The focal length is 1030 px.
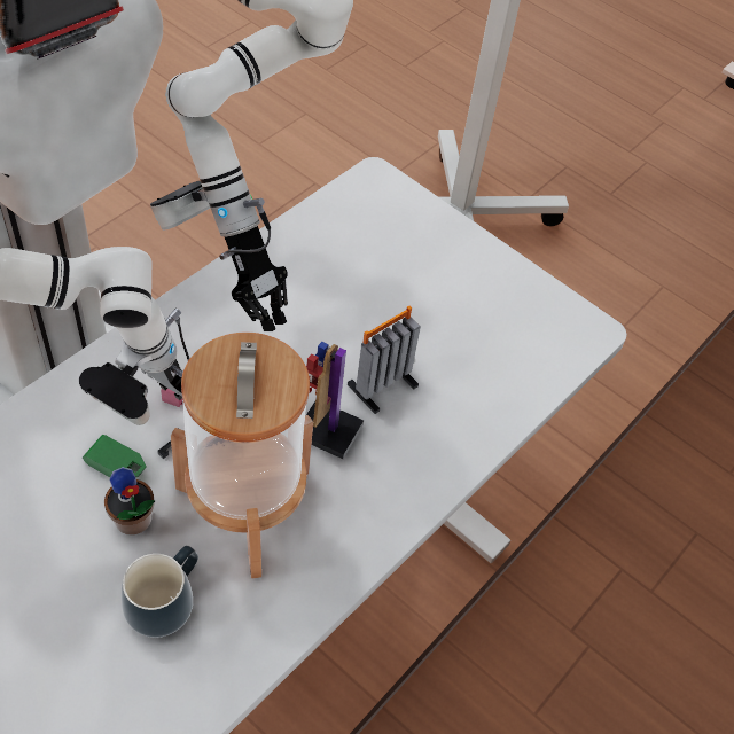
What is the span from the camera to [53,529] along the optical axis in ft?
4.715

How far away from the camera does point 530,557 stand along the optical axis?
2297mm

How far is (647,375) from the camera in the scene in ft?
8.640

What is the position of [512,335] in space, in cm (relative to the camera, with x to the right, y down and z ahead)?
(24.2, -5.3, 171.5)

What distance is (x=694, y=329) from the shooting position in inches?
107.86

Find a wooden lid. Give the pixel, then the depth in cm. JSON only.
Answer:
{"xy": [259, 375], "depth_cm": 123.1}

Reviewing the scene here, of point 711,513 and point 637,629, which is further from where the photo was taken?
point 711,513

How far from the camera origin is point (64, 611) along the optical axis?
1.367m

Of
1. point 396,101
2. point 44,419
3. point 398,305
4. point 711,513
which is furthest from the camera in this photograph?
point 396,101

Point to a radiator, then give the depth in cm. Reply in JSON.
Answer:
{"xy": [391, 362], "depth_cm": 155.8}

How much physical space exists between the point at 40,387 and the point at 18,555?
0.283m

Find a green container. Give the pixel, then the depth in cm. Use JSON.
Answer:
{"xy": [101, 455], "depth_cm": 148.3}

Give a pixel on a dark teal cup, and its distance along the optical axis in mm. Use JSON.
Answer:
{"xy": [157, 613], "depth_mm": 1295}

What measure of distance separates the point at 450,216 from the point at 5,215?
2.506 ft

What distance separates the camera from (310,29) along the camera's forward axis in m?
1.366

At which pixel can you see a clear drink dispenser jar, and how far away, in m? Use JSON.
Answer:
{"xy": [211, 465], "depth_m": 1.256}

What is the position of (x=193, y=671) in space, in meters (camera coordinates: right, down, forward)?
(-0.225, 0.395, 1.334)

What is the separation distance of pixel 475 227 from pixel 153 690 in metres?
0.979

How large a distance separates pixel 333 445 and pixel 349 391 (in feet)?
0.376

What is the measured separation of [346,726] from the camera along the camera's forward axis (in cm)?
204.2

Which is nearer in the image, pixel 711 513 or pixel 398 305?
pixel 398 305

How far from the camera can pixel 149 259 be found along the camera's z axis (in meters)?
1.199
